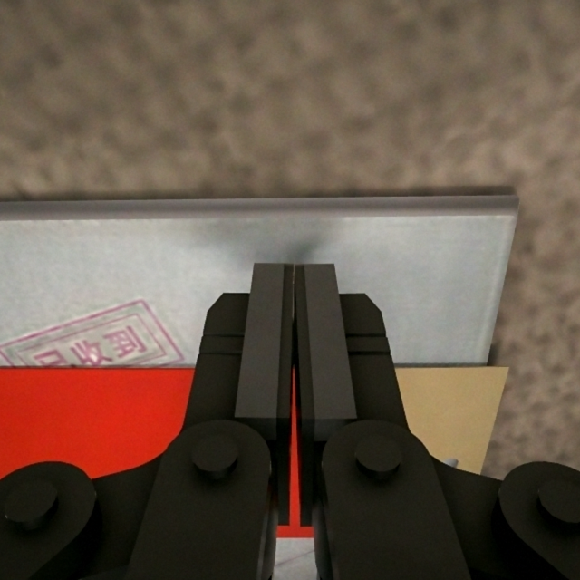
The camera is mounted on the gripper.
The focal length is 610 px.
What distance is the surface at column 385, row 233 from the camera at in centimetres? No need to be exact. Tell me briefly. 12 centimeters.
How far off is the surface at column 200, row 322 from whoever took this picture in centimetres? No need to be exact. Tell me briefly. I'd estimate 13 centimeters.
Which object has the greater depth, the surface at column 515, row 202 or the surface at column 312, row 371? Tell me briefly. Farther: the surface at column 515, row 202
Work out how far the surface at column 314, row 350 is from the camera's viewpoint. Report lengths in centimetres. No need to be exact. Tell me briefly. Estimated at 8 centimeters.
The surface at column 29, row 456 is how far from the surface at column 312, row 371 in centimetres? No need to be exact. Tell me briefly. Approximately 11 centimeters.
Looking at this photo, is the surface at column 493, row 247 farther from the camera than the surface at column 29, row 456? nope
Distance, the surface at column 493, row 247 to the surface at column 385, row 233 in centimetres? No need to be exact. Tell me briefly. Around 2 centimeters, point to point.
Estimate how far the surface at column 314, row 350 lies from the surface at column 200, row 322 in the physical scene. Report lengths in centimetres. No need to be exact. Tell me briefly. 6 centimeters or so.
